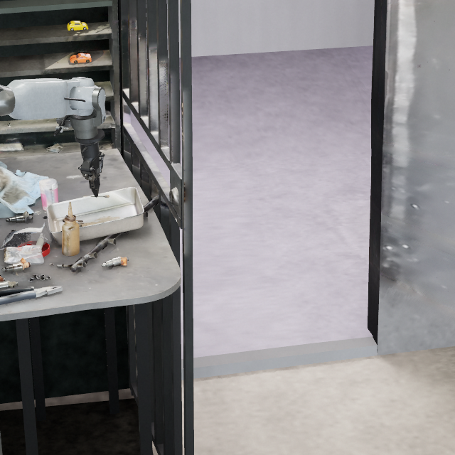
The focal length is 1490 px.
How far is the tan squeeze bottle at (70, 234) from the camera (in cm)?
417.2
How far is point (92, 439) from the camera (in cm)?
494.4
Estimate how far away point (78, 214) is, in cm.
426.2
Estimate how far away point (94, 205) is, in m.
4.26
